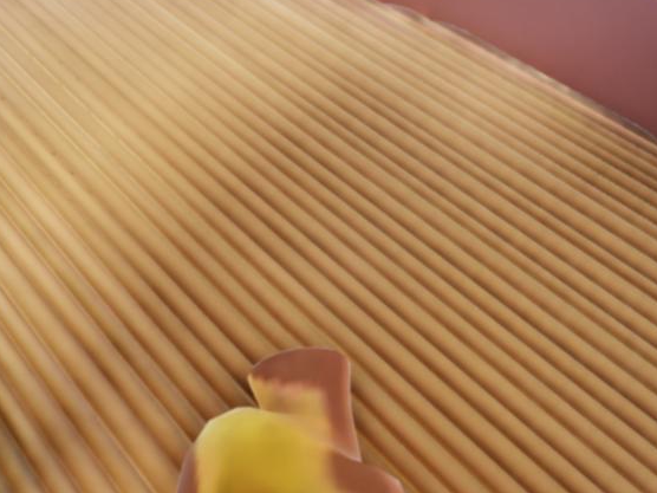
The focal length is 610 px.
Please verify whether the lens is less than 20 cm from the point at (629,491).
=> Yes.
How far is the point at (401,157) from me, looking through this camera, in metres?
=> 0.225
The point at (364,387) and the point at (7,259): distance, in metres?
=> 0.120
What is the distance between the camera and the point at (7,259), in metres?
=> 0.188
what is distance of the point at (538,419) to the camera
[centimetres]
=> 16.3
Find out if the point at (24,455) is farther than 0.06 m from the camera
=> Yes.
